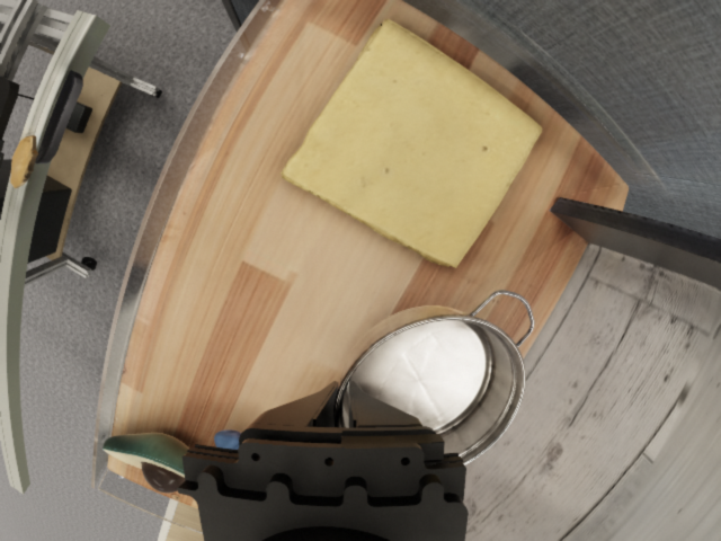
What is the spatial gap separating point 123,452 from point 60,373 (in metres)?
0.978

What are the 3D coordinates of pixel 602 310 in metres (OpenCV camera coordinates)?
(0.152, 0.025, 0.187)

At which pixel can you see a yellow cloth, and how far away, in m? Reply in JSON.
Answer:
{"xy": [423, 145], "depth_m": 0.180}

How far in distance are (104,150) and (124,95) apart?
139 mm

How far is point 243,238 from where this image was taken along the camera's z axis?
0.606 ft

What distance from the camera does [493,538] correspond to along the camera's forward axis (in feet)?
0.573

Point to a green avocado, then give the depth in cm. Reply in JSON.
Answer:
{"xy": [161, 469], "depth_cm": 17.4}

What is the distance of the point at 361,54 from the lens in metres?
0.166

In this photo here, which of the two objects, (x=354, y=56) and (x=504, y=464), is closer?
(x=354, y=56)

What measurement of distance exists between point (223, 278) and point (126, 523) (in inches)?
60.97

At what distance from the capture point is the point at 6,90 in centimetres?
12.1

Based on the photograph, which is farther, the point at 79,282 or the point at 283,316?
the point at 79,282

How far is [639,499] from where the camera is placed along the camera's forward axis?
0.354ft

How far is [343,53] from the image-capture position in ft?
0.546

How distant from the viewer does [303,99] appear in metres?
0.170

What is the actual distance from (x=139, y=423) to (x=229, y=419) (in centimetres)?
7.2

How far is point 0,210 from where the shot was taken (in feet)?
1.218

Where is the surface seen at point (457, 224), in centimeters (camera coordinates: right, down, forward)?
(5.4, -2.6, 19.2)

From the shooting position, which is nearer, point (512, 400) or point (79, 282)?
point (512, 400)
